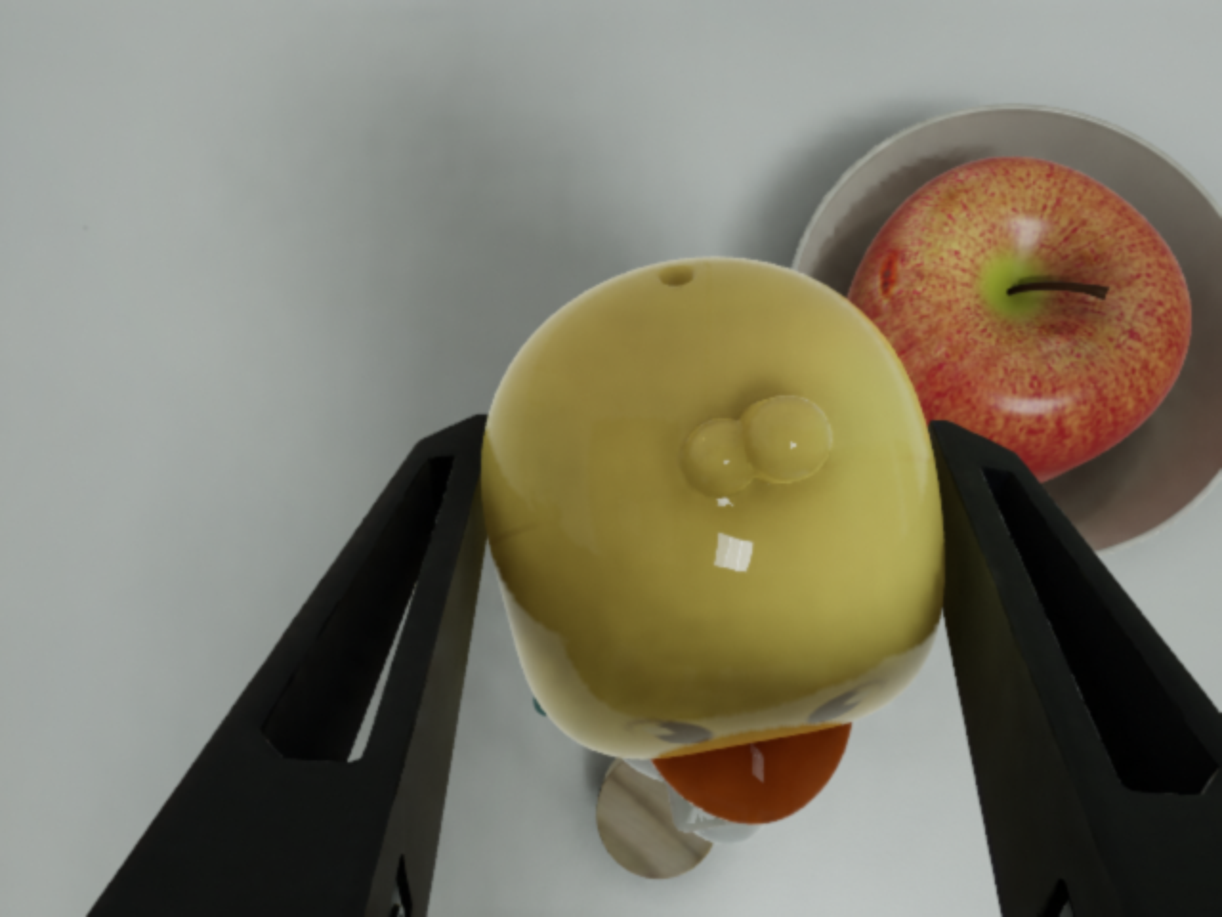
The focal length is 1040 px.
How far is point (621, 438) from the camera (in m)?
0.093
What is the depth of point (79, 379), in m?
0.307
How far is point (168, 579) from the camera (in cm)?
29.7
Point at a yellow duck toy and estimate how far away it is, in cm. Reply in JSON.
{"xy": [642, 518], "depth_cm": 9.1}
